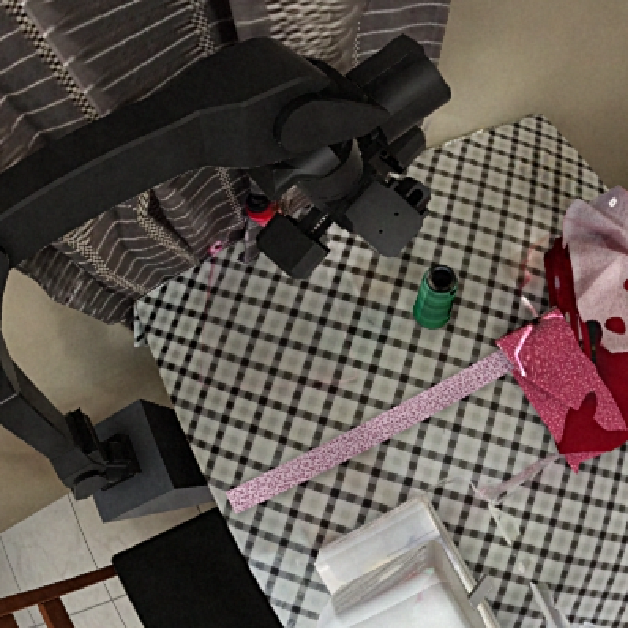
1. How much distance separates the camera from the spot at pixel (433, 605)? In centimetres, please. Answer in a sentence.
Relative to the camera, the spot at pixel (433, 605) sits at a depth of 19.5 cm.
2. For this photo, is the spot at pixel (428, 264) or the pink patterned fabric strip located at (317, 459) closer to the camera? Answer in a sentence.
Of the spot at pixel (428, 264) and the pink patterned fabric strip located at (317, 459), the camera is closer to the pink patterned fabric strip located at (317, 459).
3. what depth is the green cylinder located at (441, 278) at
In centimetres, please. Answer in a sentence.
Seen from the camera, the green cylinder located at (441, 278) lies at a depth of 46.2 cm.
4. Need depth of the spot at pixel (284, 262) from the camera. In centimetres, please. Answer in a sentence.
The estimated depth of the spot at pixel (284, 262) from the camera is 38.0 cm.
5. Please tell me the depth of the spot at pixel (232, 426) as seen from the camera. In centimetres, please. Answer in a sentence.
The camera sees the spot at pixel (232, 426) at a depth of 52.5 cm.
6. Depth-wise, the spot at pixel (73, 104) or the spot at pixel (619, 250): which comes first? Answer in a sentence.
The spot at pixel (73, 104) and the spot at pixel (619, 250) differ in depth, and the closer of them is the spot at pixel (73, 104).
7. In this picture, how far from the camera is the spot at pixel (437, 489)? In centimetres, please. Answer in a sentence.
The camera is separated from the spot at pixel (437, 489) by 46.1 cm.
